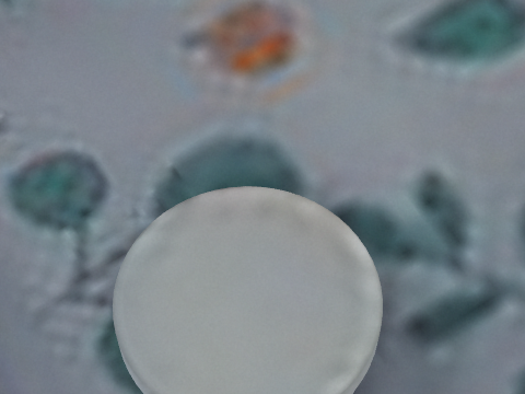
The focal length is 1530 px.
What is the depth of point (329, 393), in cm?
31.1
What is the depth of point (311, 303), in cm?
31.9
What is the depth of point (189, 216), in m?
0.328
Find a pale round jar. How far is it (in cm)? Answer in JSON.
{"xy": [283, 256], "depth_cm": 32.4}
